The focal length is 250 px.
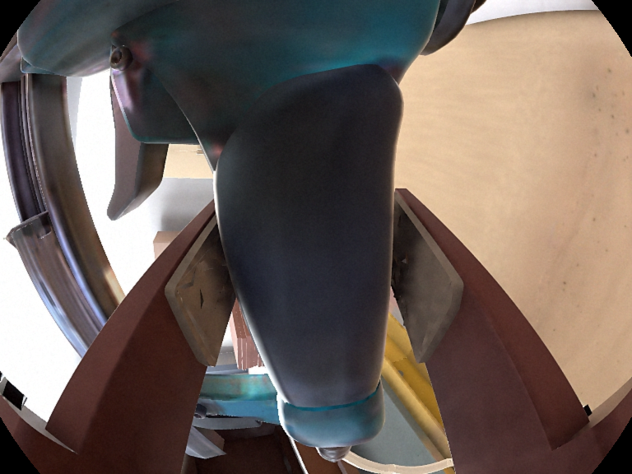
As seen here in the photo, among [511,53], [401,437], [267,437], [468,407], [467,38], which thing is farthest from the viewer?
[267,437]

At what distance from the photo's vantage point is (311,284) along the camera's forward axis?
1.79 inches

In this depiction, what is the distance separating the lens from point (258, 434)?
1.763 feet

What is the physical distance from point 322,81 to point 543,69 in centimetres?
18.6

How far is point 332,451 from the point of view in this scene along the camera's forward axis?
0.10 meters

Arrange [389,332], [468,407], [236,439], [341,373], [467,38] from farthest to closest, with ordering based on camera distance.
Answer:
[236,439] > [389,332] > [467,38] > [341,373] > [468,407]

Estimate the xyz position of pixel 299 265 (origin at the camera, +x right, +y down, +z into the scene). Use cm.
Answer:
(-0.3, 0.5, 4.4)

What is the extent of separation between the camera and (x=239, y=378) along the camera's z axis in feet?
0.29

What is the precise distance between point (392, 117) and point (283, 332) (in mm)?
46

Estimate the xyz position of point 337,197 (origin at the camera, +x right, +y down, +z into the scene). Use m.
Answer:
(0.003, -0.006, 0.039)

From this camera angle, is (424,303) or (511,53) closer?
(424,303)

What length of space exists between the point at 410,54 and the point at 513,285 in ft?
0.54

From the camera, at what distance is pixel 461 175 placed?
17.2 cm

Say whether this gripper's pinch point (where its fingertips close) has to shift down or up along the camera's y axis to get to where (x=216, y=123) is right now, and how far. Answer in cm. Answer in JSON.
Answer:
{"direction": "up", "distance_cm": 1.6}

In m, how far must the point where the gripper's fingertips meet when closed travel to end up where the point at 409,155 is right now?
0.19

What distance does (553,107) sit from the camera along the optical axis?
0.09m

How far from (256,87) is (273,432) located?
79.2cm

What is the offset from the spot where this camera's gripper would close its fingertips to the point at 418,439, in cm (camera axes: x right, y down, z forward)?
(12.5, 24.8, 14.5)

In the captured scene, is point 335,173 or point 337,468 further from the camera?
point 337,468

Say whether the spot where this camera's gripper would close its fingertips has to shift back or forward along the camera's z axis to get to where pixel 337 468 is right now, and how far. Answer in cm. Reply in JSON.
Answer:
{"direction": "forward", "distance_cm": 20.0}

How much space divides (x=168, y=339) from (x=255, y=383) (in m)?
0.07

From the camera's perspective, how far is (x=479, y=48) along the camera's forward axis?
133 millimetres

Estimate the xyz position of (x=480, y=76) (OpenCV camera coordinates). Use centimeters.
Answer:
(13.1, -12.7, 14.0)

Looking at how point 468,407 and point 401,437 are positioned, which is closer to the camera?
point 468,407

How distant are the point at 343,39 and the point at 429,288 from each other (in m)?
0.05

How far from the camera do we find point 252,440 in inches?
20.73

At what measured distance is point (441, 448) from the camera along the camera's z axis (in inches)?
7.86
